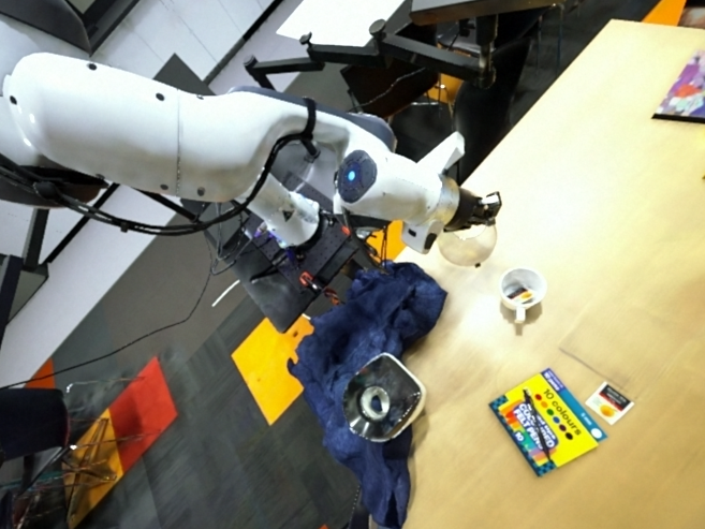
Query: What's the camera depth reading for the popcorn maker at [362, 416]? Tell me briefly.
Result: 52.8 cm, roughly.
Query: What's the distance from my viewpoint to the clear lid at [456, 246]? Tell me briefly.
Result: Approximately 56.5 cm.
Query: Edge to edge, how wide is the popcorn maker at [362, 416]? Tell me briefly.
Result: It measures about 16.1 cm.
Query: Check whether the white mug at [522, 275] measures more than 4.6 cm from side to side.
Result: Yes
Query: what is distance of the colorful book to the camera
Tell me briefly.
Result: Around 65.4 cm.
